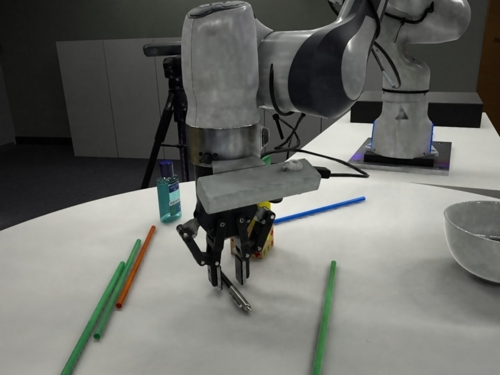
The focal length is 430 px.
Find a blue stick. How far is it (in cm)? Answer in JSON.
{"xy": [349, 202], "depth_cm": 86.9}
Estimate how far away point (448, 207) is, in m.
0.625
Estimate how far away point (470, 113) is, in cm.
155.3
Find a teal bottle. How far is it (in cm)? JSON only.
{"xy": [172, 208], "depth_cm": 80.1}
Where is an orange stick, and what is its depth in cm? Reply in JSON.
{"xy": [138, 262], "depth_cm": 65.1}
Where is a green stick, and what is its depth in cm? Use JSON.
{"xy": [318, 356], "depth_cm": 44.5}
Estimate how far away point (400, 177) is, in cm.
103.7
